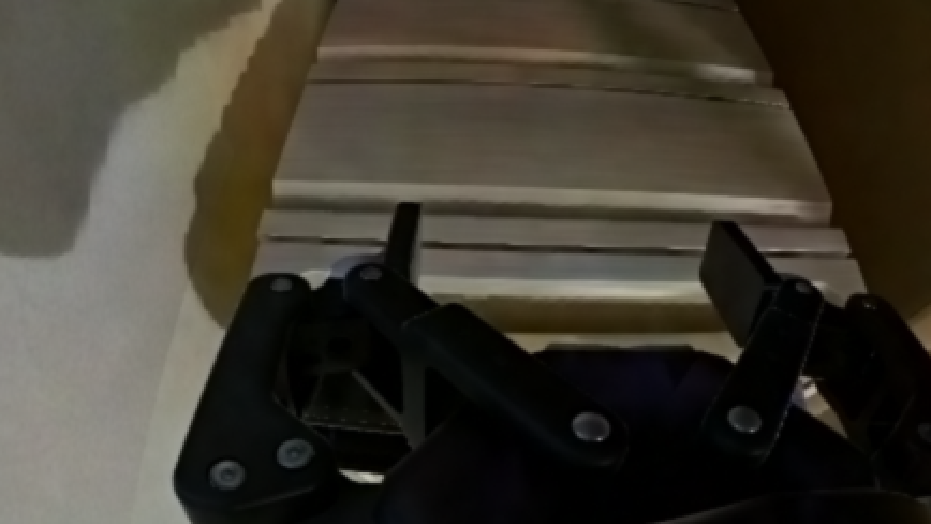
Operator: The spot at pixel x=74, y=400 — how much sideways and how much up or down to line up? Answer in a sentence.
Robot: You point straight at the spot at pixel x=74, y=400 after moving 254 mm to the left and 125 mm down.
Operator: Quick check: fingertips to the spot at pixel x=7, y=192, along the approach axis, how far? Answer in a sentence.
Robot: Depth-wise, along the approach, the spot at pixel x=7, y=192 lies in front of the fingers by 22 mm.
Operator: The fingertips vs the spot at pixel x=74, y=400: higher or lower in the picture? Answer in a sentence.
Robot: In the picture, the fingertips appear higher than the spot at pixel x=74, y=400.
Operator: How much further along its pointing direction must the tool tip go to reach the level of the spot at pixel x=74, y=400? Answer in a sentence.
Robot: Projected onto the approach axis, the distance from the fingertips to the spot at pixel x=74, y=400 comes to 16 mm.
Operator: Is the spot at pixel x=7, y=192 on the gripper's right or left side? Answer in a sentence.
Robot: For alignment with the spot at pixel x=7, y=192, the direction of travel is left.
